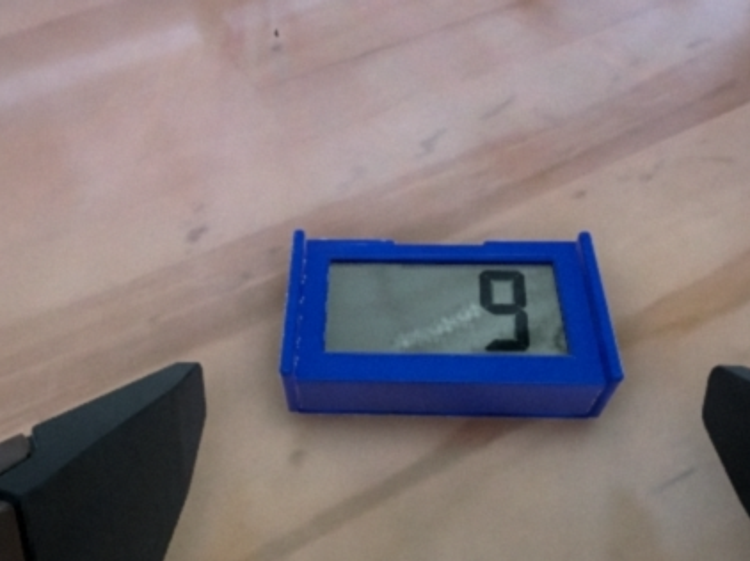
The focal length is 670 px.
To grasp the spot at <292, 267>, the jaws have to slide left.
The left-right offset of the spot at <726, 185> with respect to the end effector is seven centimetres to the right.
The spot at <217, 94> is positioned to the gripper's left.
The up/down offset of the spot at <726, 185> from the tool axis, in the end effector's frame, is two centimetres up.
